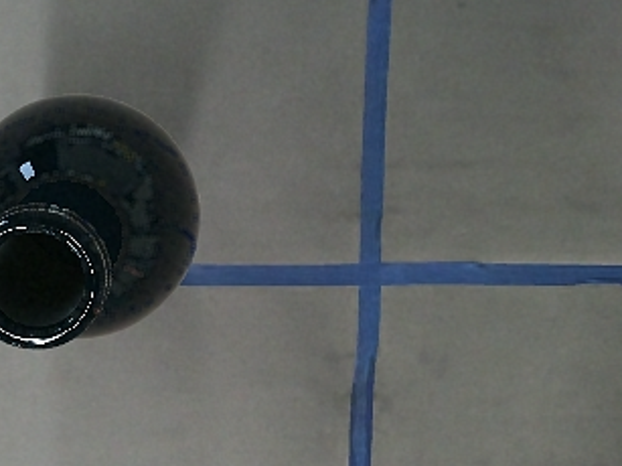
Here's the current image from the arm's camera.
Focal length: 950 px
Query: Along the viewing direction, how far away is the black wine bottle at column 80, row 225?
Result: 0.173 m
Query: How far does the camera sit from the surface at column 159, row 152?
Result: 0.255 m
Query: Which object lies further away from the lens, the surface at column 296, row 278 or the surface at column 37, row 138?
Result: the surface at column 296, row 278
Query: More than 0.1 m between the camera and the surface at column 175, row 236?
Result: yes
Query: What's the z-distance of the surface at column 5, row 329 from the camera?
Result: 0.172 m
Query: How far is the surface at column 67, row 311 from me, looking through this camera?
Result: 0.184 m
